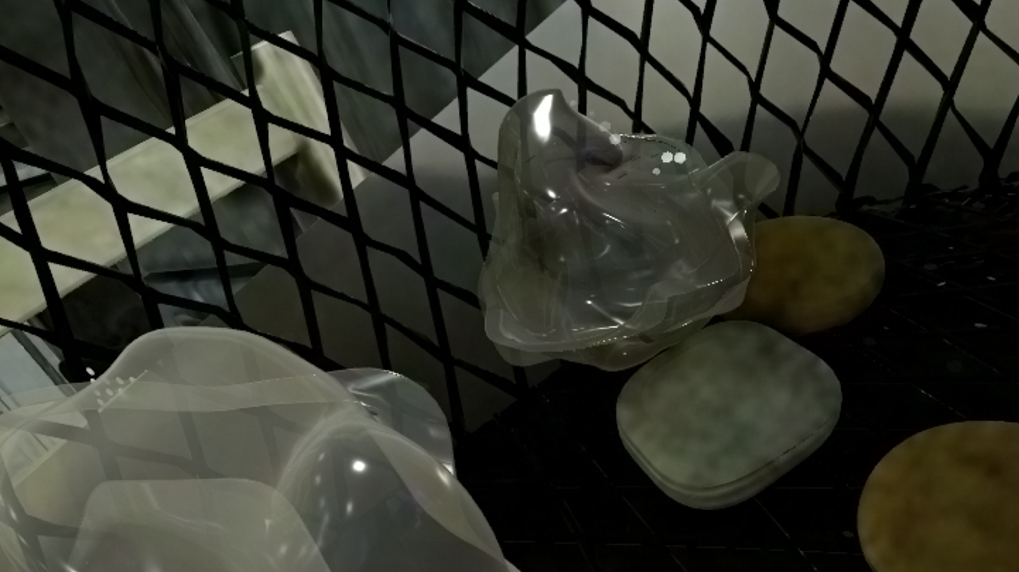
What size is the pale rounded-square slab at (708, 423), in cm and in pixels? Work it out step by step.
Real size: about 2.4 cm
Edges: (644, 470), (809, 350)
Size in the image = sqrt((809 - 644)^2 + (470 - 350)^2) = 204 px
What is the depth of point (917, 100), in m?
0.16
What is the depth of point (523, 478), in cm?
9.8
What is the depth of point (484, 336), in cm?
13.9
